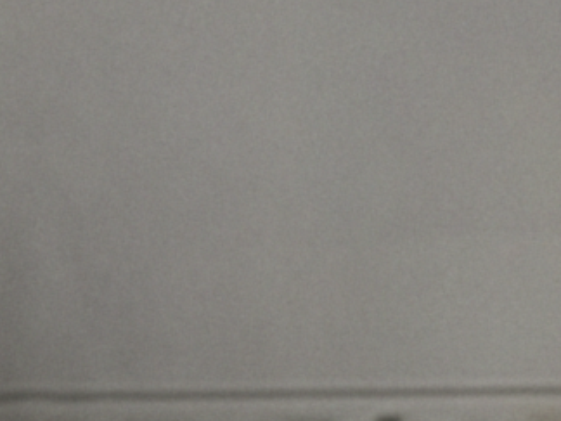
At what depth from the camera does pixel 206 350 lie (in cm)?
39.3

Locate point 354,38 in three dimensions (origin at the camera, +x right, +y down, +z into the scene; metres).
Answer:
(0.020, -0.047, 0.389)

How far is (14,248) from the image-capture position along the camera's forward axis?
392 mm

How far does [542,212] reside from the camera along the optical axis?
39.1cm

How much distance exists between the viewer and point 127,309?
0.393 metres

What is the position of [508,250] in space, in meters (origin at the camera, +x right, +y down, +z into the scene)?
(0.063, 0.011, 0.392)

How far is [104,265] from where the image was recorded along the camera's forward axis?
15.43 inches

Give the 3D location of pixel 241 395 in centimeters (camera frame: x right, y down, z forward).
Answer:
(-1.1, 5.1, 39.4)

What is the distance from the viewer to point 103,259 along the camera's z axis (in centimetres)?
39.2

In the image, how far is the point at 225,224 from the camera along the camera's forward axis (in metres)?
0.391

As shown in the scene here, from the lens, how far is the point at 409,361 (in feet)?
1.290

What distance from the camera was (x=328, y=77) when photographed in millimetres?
390
